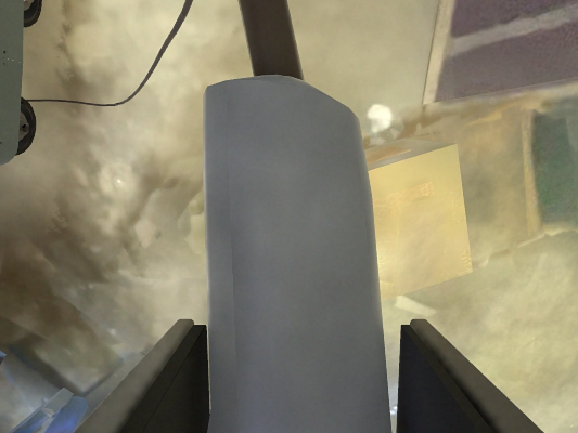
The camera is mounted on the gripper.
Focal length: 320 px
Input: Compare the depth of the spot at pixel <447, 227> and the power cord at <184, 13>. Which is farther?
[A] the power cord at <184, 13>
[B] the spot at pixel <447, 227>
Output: B
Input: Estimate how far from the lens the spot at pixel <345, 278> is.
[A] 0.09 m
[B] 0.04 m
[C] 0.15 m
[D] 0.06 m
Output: D
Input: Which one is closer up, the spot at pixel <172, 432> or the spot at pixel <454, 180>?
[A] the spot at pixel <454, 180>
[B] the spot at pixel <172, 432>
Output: B
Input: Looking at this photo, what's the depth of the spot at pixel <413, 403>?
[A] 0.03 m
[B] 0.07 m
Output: B
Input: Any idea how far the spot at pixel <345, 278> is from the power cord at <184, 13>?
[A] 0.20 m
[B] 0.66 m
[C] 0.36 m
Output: C
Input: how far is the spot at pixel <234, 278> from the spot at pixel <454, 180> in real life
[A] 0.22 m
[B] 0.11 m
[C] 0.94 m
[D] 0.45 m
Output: C
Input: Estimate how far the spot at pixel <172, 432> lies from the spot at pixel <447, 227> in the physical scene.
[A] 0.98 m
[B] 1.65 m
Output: A
